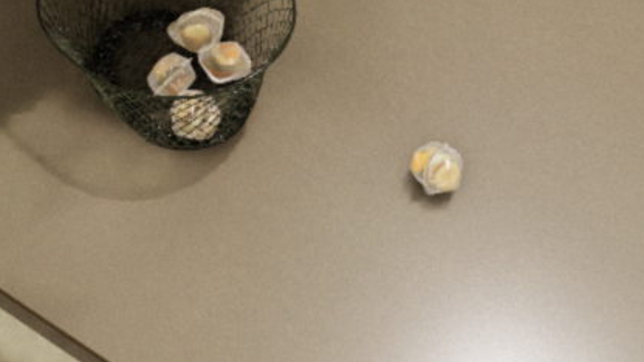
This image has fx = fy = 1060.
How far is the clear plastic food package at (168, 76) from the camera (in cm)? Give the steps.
Real size ≈ 3.7 cm
Opposite edges: (151, 88), (190, 63)
Size in the image = √((190 − 151)² + (88 − 63)²) = 46 px
Depth = focal length × real size ÷ size in the image = 1060 × 3.7 ÷ 46 = 85.3 cm
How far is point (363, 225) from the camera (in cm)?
83.2
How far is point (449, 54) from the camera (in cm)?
94.8
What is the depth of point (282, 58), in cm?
92.9
